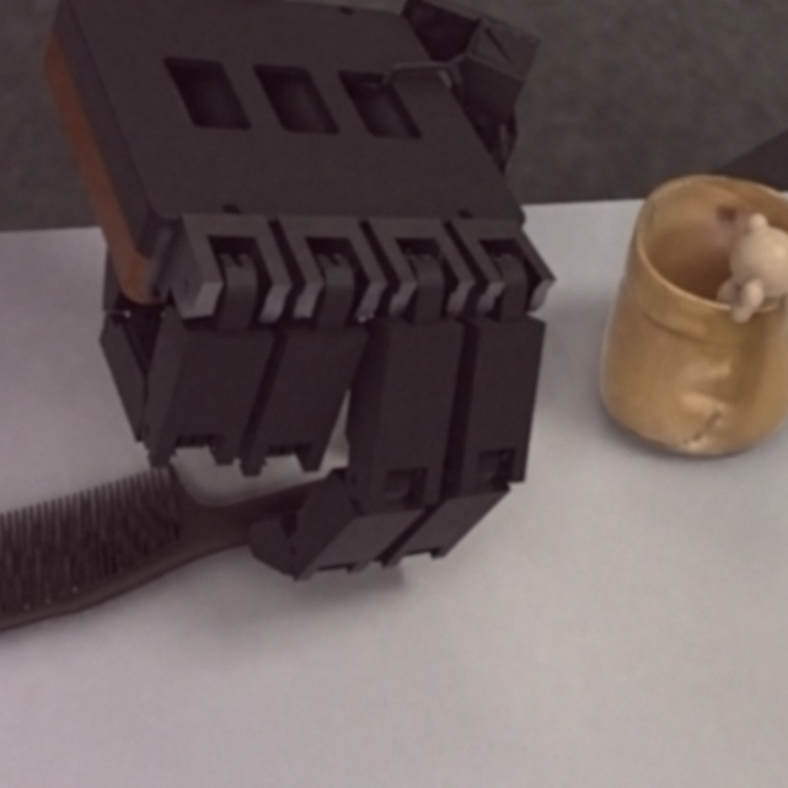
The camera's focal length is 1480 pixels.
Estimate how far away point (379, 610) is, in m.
0.518
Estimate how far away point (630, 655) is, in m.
0.514
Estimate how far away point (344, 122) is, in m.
0.476
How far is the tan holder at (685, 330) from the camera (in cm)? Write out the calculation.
True size ≈ 10.9 cm
Edge pixels: (698, 453), (712, 176)
Apparent size = √((712 - 698)² + (453 - 176)²) = 277 px
Depth = focal length · true size / apparent size = 1480 · 10.9 / 277 = 58.2 cm
